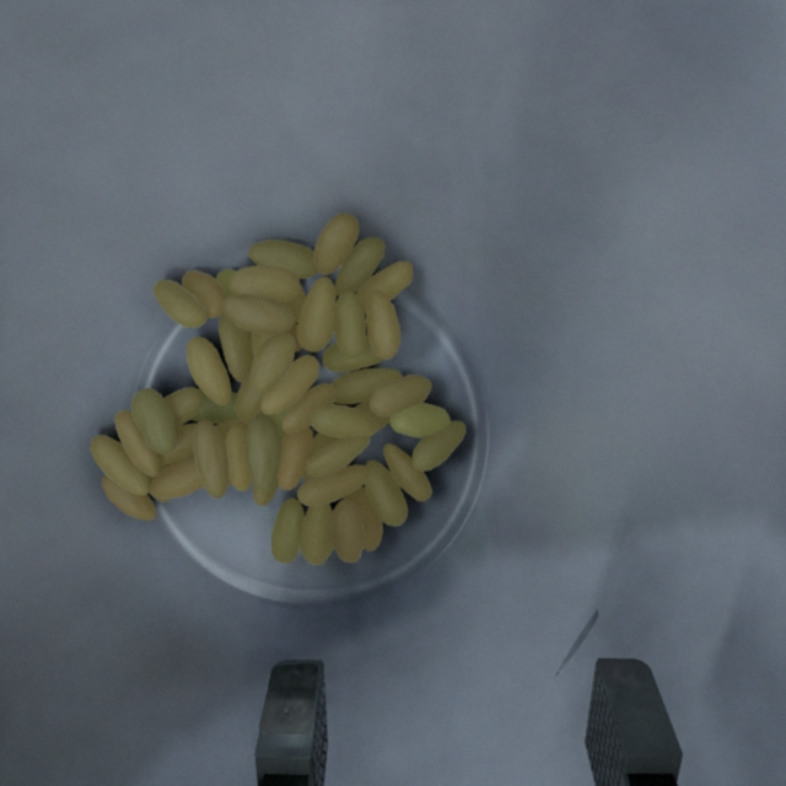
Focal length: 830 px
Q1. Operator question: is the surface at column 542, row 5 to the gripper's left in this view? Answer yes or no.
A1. No

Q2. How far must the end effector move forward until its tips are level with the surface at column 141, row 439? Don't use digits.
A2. Nine centimetres

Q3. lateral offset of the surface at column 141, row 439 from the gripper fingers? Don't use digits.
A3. Left: seven centimetres

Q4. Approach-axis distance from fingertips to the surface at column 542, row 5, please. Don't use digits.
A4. Four centimetres

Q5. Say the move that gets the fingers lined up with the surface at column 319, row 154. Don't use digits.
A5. Left: three centimetres / up: seven centimetres

